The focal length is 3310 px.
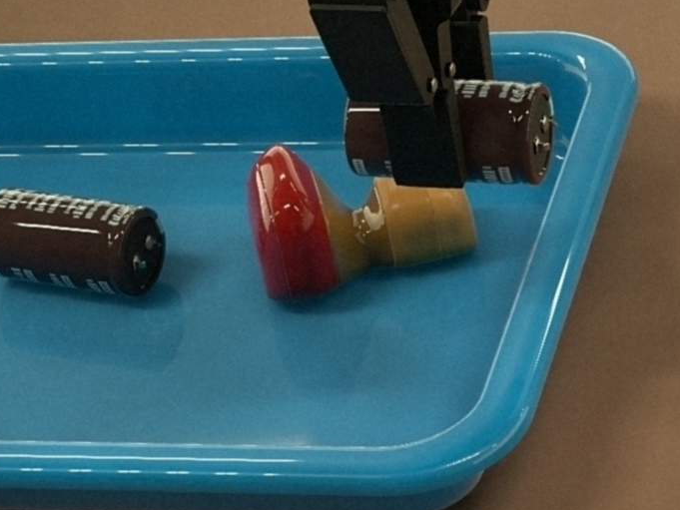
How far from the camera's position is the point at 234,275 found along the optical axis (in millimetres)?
1180

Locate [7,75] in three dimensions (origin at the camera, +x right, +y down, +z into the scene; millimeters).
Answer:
(-128, -69, 1269)

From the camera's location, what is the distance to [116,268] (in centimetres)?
115.9

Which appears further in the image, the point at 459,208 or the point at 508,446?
the point at 459,208

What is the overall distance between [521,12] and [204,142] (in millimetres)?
142

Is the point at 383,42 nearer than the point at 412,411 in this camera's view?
Yes

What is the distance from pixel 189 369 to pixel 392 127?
0.151 m

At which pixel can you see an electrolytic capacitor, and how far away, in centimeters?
(506, 118), 103.0 centimeters

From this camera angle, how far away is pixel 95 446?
1.050 meters

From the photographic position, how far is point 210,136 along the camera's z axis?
125.5 centimetres

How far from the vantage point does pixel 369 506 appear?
3.429 feet

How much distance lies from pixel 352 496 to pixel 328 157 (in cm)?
22.2

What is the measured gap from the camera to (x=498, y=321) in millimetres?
1127

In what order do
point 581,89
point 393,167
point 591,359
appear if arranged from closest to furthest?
point 393,167 → point 591,359 → point 581,89

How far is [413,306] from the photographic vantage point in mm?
1144

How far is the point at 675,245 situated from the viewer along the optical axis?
1152 millimetres

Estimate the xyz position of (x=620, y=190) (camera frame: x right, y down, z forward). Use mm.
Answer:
(100, -23, 1187)

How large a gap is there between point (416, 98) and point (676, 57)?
28.9 centimetres

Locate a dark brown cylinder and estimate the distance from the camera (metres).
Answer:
(105, 242), 1.161 metres
